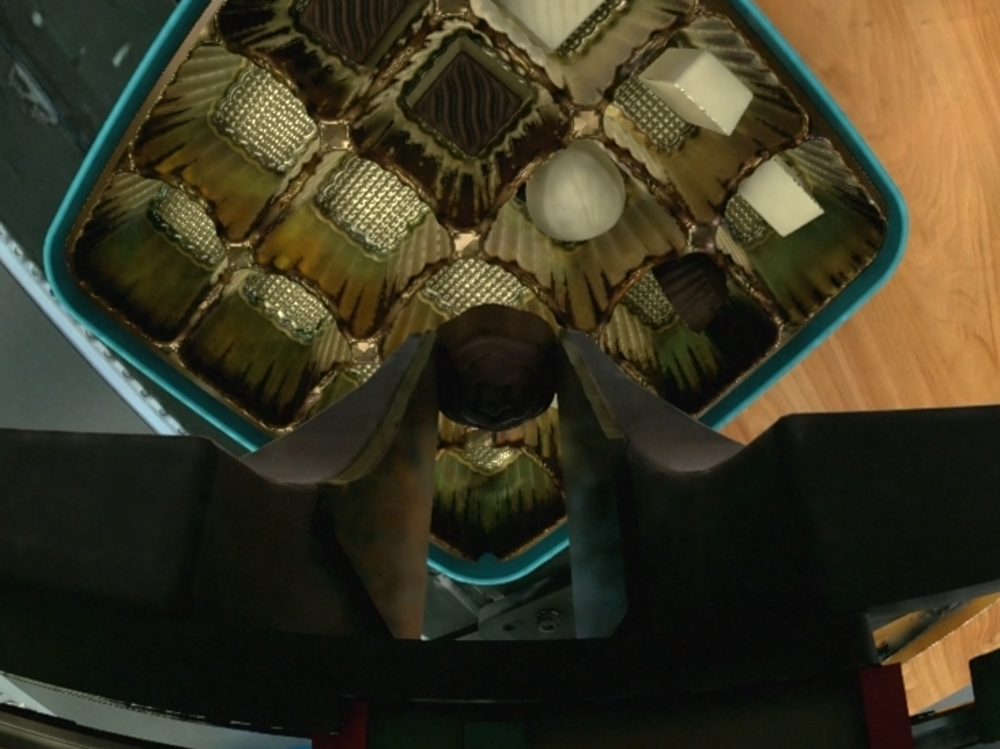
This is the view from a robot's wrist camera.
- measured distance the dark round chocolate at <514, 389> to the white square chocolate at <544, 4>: 4.2 inches
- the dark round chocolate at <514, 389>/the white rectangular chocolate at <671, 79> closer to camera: the dark round chocolate
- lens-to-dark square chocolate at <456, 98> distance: 7.4 inches
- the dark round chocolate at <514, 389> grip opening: 1.0 inches
